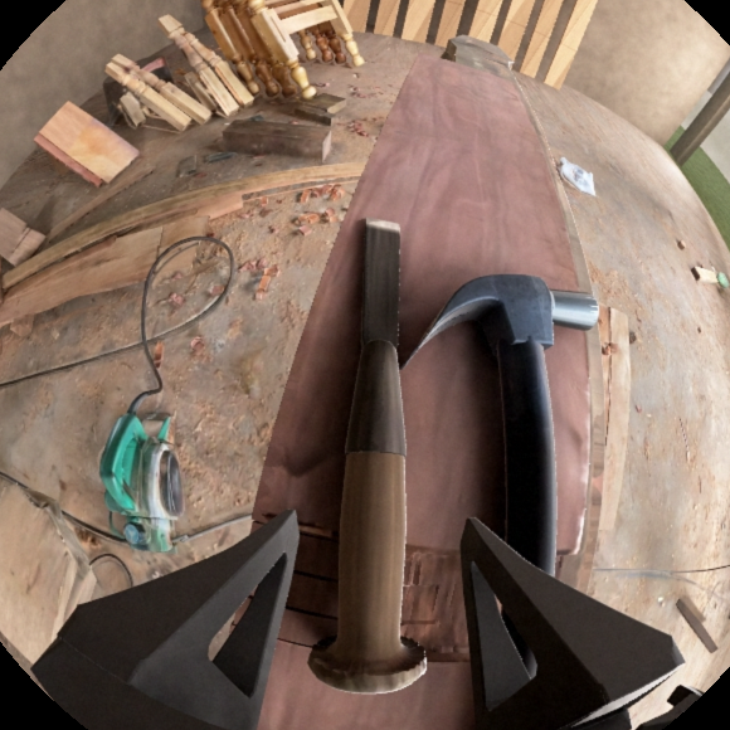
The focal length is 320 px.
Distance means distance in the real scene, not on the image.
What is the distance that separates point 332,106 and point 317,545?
135.0 centimetres

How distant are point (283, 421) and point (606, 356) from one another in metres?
0.770

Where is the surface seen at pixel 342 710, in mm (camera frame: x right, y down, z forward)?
(-13, 175, 97)

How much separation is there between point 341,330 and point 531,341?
97 mm

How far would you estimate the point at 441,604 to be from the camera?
134 millimetres

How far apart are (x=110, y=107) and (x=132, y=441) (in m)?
1.571

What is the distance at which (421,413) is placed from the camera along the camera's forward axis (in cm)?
15.5

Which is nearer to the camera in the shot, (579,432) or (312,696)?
(312,696)

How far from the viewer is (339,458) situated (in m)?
0.144

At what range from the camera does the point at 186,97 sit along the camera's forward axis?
0.816 metres

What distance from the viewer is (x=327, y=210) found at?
784mm

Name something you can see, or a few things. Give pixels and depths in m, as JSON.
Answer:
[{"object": "chisel", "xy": [363, 628], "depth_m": 0.093}, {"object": "dark timber block", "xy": [315, 147], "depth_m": 0.822}, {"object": "long wooden batten", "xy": [136, 218], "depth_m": 0.664}, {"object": "rough pale slab", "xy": [68, 559], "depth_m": 0.308}]

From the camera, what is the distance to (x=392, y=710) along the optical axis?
0.099 m

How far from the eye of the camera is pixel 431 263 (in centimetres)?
18.8

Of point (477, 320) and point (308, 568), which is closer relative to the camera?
point (308, 568)

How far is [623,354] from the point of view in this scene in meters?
0.629

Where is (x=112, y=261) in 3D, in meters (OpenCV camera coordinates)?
(-0.629, -0.251, 0.607)

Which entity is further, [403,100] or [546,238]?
[403,100]
